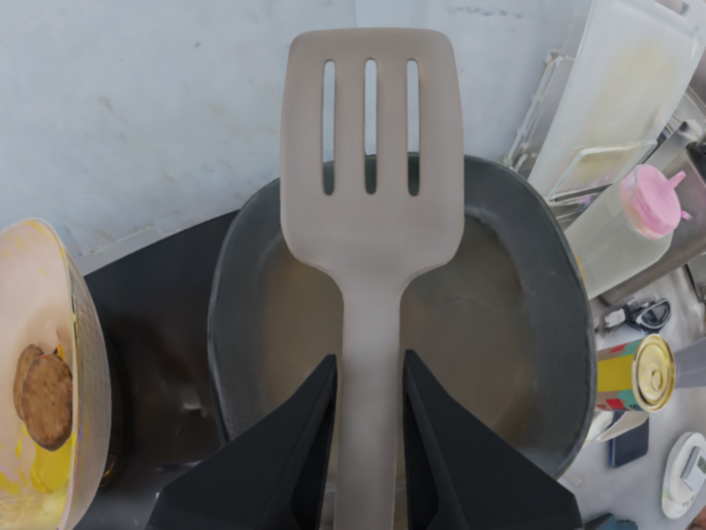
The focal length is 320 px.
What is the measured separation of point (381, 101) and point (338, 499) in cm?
14.8

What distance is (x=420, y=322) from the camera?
216 millimetres

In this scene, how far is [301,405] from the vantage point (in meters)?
0.071

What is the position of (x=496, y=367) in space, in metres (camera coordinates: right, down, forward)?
(0.101, 0.072, 0.199)

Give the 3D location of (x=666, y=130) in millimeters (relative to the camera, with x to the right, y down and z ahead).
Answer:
(529, -228, 312)

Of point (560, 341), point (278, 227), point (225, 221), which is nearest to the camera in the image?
point (560, 341)

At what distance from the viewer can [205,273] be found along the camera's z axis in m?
0.278

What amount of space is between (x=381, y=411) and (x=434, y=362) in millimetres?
118

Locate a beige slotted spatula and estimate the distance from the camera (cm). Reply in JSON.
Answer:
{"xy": [372, 250], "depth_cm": 12.6}

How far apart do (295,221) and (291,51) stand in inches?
2.97

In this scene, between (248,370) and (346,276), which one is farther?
(248,370)

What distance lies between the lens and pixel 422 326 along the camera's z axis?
0.214 m

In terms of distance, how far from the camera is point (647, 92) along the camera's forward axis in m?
0.219

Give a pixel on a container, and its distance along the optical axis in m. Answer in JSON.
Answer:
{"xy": [639, 367], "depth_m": 0.178}

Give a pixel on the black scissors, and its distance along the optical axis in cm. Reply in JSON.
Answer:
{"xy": [636, 319], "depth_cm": 30.7}

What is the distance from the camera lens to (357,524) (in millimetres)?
82

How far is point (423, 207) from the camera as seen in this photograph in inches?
4.87

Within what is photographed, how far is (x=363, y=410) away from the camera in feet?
0.320

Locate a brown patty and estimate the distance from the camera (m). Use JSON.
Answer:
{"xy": [42, 425], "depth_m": 0.156}

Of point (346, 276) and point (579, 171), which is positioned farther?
point (579, 171)

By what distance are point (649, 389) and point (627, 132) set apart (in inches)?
12.49
